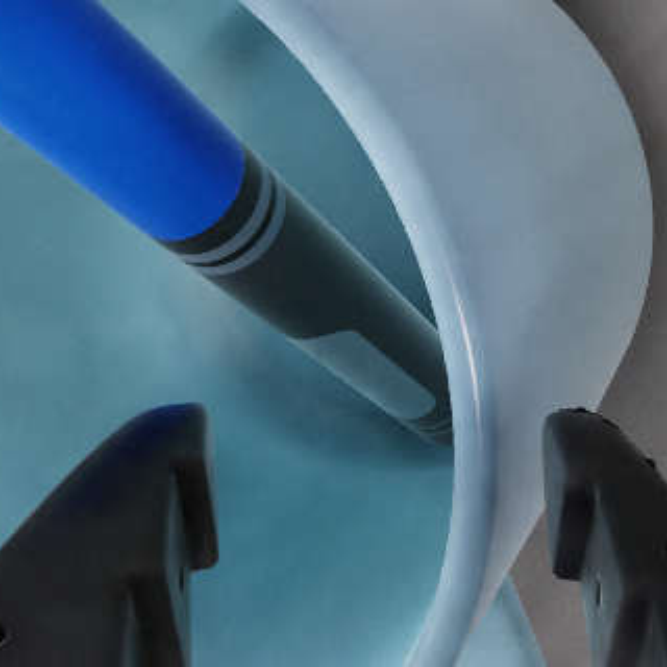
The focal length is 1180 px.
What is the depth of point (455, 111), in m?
0.097
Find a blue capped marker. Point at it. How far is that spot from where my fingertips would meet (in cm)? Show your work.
Where the fingertips would meet: pixel (320, 428), depth ≈ 8.6 cm
Blue capped marker: pixel (399, 365), depth ≈ 16.4 cm
Ahead = object depth − fingertip depth = 16.4 − 8.6 = 7.8 cm
Right of the fingertips ≈ 0.8 cm
Down from the fingertips ≈ -0.2 cm
Straight-line distance = √(ahead² + right² + down²) = √(7.8² + 0.8² + (-0.2)²) = 7.8 cm
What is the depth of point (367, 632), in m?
0.140
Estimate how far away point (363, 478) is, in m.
0.202
